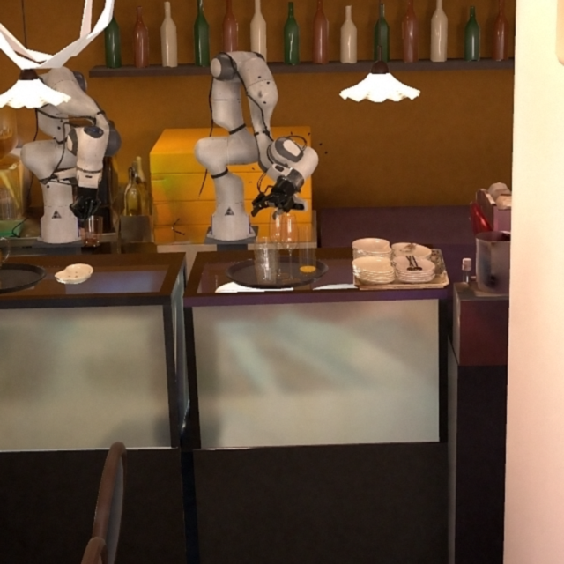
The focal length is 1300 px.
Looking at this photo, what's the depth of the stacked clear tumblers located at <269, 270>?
Around 4.34 m
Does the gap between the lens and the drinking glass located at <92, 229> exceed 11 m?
No
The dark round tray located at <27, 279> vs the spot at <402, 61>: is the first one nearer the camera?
Yes
